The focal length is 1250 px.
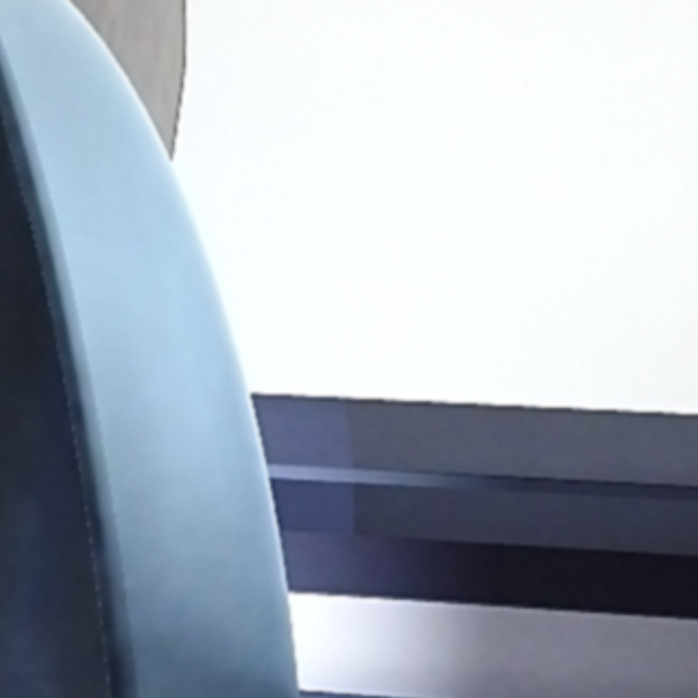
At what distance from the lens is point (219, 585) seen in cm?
9.9

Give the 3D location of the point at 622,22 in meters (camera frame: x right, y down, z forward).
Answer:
(0.192, -0.231, 0.916)

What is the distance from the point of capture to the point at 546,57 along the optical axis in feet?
3.12

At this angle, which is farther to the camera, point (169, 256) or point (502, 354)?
point (502, 354)

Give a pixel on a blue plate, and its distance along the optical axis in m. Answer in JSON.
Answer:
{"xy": [88, 566], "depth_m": 0.164}

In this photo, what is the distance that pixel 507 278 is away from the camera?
1.23 meters

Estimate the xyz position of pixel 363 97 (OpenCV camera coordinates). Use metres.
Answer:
(0.010, -0.198, 0.997)

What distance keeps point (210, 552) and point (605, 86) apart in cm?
92.6

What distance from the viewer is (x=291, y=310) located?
1.31 meters

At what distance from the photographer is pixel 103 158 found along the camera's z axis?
0.358 ft

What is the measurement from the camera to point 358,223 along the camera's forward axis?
1157mm

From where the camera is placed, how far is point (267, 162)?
1.08 m

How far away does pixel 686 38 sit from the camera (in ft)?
3.04

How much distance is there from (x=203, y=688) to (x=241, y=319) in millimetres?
1239

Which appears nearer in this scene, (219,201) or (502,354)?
(219,201)

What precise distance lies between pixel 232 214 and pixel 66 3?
1.03 meters
